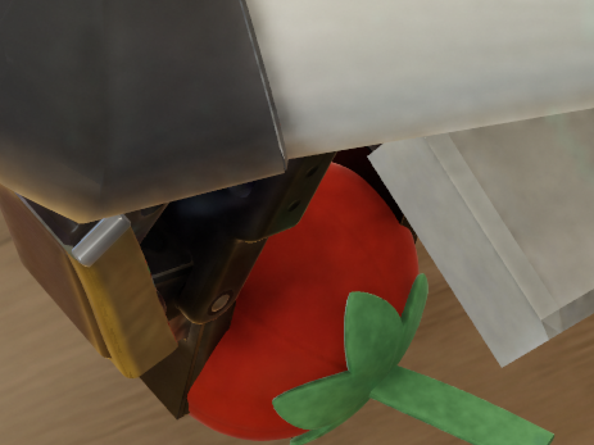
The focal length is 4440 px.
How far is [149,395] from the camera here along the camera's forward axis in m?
0.940

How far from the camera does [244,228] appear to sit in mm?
766

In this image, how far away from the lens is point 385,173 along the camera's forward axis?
652 mm

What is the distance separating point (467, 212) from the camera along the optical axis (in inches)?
25.12

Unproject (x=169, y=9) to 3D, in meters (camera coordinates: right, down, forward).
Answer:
(-0.014, -0.024, 0.501)

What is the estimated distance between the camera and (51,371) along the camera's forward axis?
0.945m

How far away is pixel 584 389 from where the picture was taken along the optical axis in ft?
3.091

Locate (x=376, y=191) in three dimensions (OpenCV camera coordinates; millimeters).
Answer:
(15, -6, 824)

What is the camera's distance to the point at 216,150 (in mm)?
524

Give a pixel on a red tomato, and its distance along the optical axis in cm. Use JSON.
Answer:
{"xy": [347, 299], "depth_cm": 80.7}

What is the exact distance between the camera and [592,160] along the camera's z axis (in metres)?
0.644
